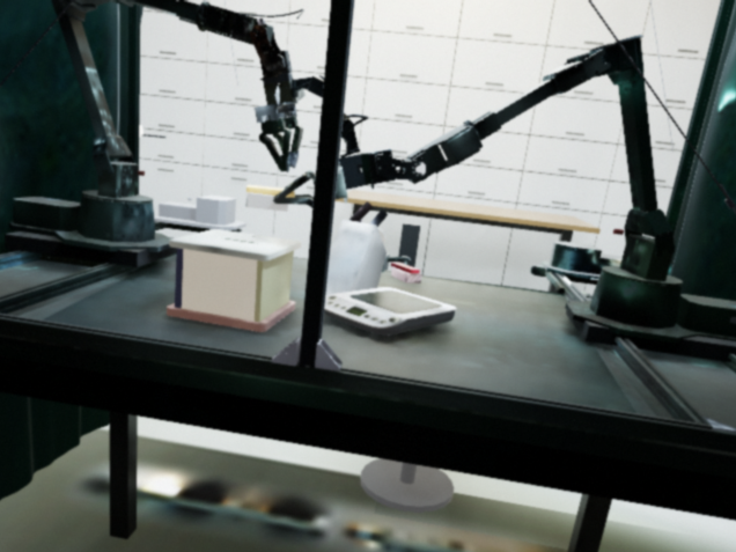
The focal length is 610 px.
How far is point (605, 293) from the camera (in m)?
1.008
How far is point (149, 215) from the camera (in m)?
1.132
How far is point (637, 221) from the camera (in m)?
0.989
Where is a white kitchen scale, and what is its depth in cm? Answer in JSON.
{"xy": [380, 311], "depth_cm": 91.3}
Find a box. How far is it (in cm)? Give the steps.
Position in the image: (249, 300)
Edges: (176, 271), (290, 287)
Size in the image = √((290 − 176)² + (287 − 271)²) = 115 px
Physical size ≈ 17.7 cm
Distance from the camera = focal length × physical size ÷ size in the image = 610 × 17.7 ÷ 115 = 93.9 cm
